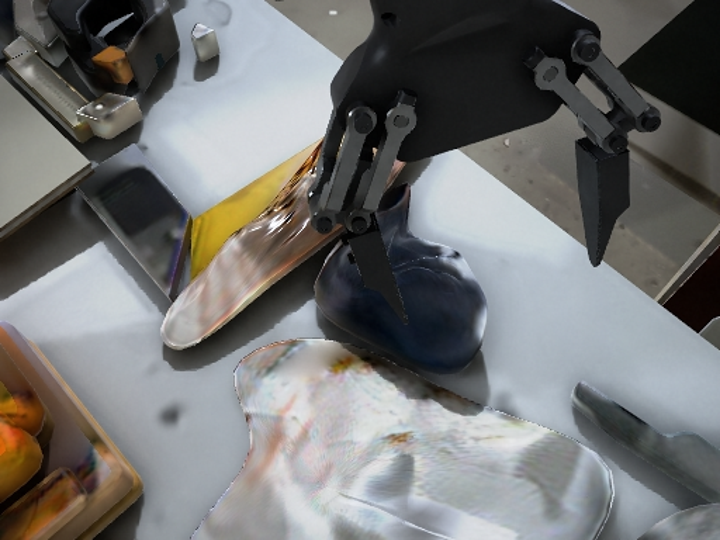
- Compute the norm of the vector from the small grey block at column 203, row 33 to the spot at pixel column 426, row 339.
A) 16 cm B) 27 cm
- B) 27 cm
- I want to know how far the spot at pixel column 415, row 346 is from the spot at pixel column 712, row 132.
A) 206 cm B) 132 cm C) 85 cm D) 54 cm
- B) 132 cm
- What depth does the camera see the spot at pixel column 303, row 335 at?
A) 16 cm B) 34 cm
- B) 34 cm
- Is the small grey block at column 203, row 33 more distant from the camera than 30 cm?
A) Yes B) No
- A) Yes
- What's the distance between the spot at pixel column 533, row 428 and the spot at pixel column 428, row 228?
A) 43 cm B) 78 cm C) 13 cm D) 24 cm
- C) 13 cm
